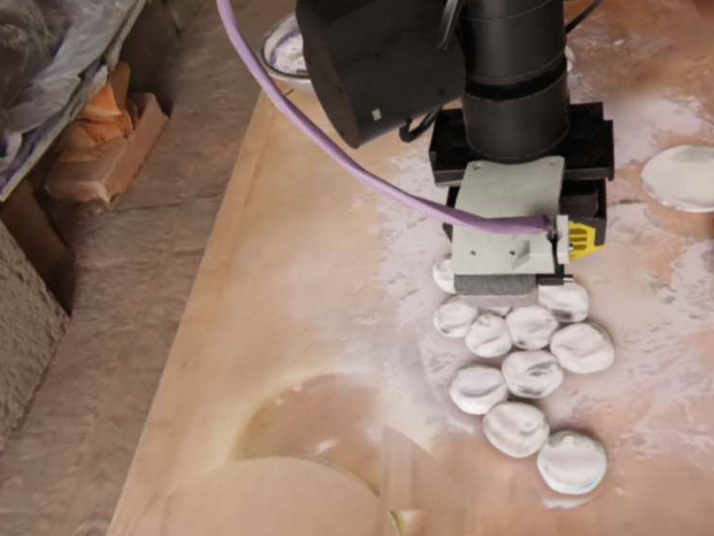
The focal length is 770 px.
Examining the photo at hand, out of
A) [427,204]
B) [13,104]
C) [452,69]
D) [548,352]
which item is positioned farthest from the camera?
[13,104]

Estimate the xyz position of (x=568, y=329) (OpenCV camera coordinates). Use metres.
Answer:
(0.122, 0.035, 0.444)

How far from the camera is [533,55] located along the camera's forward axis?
369 mm

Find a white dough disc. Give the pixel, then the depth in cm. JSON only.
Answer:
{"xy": [668, 181], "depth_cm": 52.6}

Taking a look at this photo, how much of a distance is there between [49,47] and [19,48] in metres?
0.071

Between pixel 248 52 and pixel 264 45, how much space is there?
0.386m

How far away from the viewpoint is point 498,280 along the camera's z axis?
39.3cm

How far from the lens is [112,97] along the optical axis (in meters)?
1.104

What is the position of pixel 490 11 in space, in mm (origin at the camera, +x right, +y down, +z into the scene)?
(61, -117, 353)

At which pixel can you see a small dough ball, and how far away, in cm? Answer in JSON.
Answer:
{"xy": [581, 453], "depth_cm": 38.7}

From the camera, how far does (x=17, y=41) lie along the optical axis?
99.1cm

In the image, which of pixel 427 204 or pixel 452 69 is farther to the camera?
pixel 452 69

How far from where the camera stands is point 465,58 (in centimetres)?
36.4

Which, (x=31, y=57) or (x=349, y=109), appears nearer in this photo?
(x=349, y=109)

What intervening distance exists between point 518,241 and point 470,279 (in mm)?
31

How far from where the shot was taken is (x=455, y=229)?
0.400m

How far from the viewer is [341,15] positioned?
0.326m

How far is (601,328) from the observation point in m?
0.441

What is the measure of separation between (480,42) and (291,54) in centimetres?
38.5
